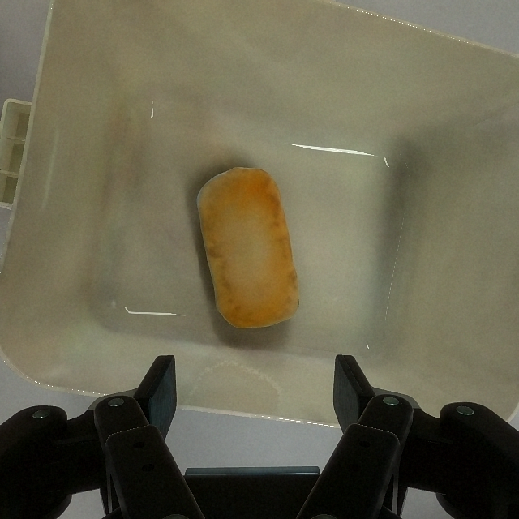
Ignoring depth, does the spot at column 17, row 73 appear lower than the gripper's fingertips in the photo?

no

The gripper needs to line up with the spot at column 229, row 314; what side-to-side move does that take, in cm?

1.8 to the left

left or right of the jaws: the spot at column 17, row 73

left

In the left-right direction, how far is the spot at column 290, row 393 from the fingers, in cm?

1.8 to the right

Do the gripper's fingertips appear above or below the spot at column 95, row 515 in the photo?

above

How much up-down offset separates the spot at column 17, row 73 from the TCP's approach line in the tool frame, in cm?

15.0 up

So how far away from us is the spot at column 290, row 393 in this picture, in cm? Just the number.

23.6

